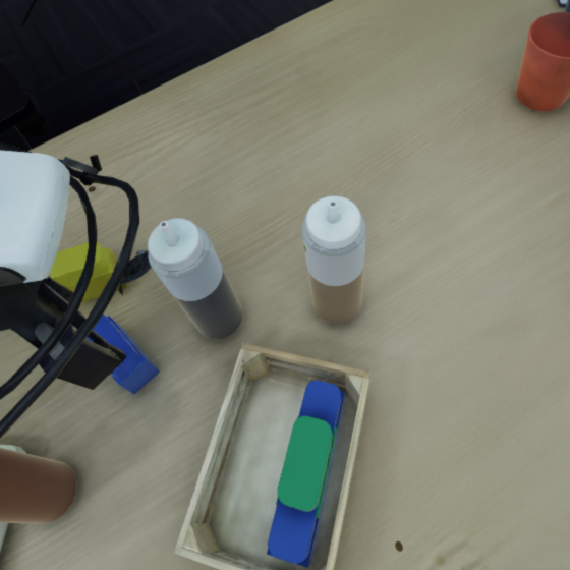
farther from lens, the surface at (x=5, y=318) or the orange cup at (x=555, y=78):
the orange cup at (x=555, y=78)
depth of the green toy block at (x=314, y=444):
360 mm
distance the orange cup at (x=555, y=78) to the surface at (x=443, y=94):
126 mm
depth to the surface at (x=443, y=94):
597 mm
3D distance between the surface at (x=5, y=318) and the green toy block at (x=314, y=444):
219 mm
